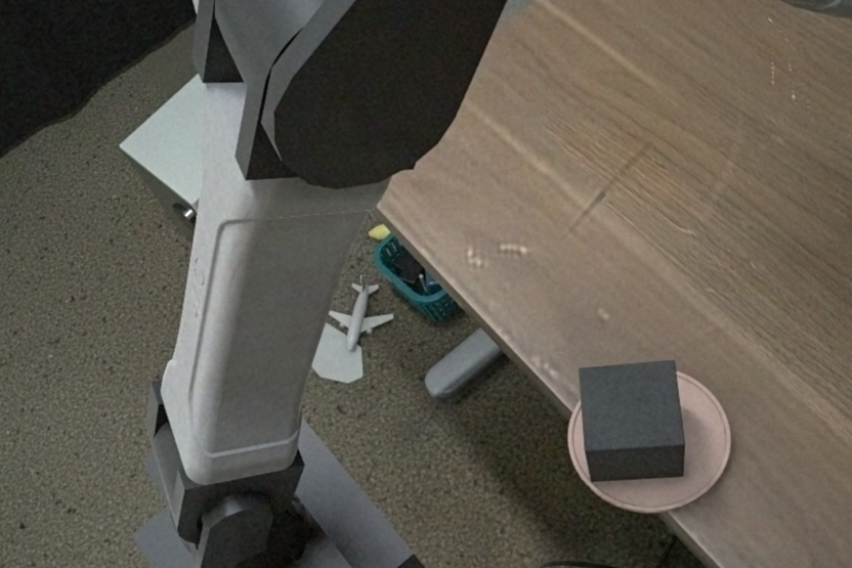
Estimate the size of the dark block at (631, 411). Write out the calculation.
True size ≈ 7.1 cm
Edge pixels: (628, 363), (636, 479)
Size in the image = √((636 - 628)² + (479 - 363)²) = 116 px
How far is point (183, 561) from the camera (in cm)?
62.3
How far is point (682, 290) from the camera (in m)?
0.616
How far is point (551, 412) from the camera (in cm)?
152.4
